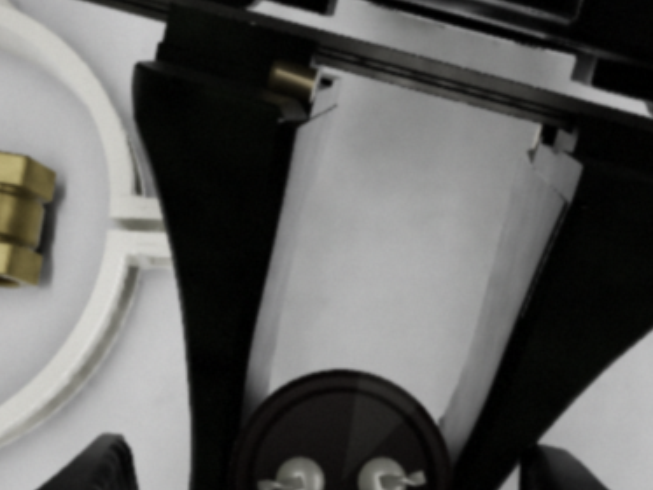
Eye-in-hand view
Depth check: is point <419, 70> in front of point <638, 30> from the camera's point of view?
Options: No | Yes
No

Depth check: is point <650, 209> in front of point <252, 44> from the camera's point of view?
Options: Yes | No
Yes

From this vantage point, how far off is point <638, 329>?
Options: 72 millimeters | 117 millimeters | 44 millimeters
117 millimeters

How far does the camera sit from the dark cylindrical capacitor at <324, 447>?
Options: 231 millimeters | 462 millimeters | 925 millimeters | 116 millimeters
116 millimeters

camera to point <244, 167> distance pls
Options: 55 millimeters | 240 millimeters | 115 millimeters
115 millimeters

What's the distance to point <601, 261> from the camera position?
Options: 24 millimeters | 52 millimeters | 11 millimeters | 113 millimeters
113 millimeters

